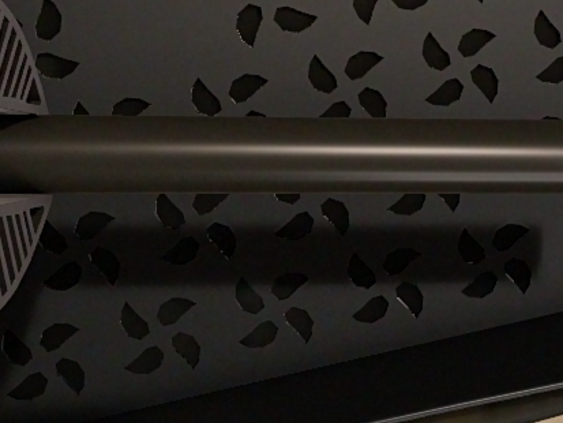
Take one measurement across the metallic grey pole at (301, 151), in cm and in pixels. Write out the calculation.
Real size: about 1.3 cm
Opposite edges: (301, 117), (301, 193)
Apparent size = 193 - 117 = 76 px
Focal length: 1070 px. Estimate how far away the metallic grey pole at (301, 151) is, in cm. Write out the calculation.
Depth = focal length * real size / apparent size = 1070 * 1.3 / 76 = 18.3 cm
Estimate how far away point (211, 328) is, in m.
0.265
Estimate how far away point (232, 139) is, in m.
0.178
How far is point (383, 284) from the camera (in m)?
0.269
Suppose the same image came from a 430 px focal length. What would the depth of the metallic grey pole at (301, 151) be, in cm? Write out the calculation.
Depth = focal length * real size / apparent size = 430 * 1.3 / 76 = 7.4 cm
